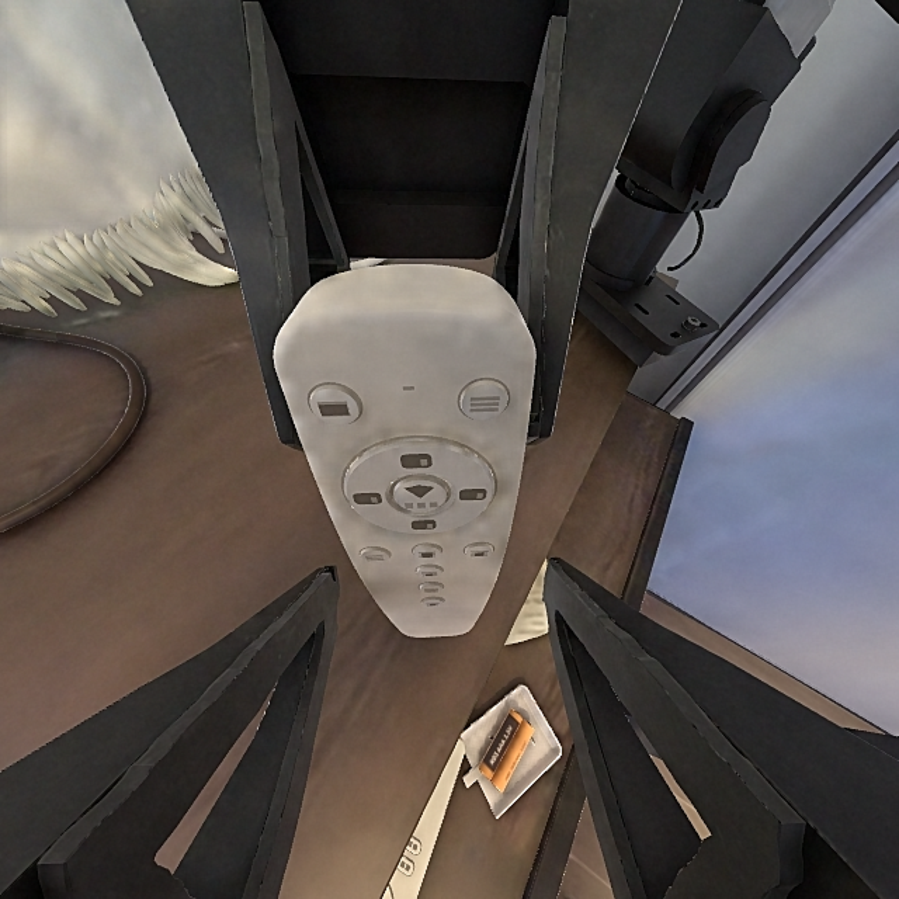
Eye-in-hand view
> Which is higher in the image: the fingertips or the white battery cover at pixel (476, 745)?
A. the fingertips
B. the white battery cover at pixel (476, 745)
A
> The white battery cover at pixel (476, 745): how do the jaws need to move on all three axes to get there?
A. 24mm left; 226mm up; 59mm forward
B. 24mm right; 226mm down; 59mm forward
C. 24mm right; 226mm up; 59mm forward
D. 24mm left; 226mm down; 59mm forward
B
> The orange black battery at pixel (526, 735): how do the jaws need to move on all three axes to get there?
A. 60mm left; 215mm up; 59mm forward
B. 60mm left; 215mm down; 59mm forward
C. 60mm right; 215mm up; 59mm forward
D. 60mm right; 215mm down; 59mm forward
D
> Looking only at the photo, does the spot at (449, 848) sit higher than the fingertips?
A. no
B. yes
A
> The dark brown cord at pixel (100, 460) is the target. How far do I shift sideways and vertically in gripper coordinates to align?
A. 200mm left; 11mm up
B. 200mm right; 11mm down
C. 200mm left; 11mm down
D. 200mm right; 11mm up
C
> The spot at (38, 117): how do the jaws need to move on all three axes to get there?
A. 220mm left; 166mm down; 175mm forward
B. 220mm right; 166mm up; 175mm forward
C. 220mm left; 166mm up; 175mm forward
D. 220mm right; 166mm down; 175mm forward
C
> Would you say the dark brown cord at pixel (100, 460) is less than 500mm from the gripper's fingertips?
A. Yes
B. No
A
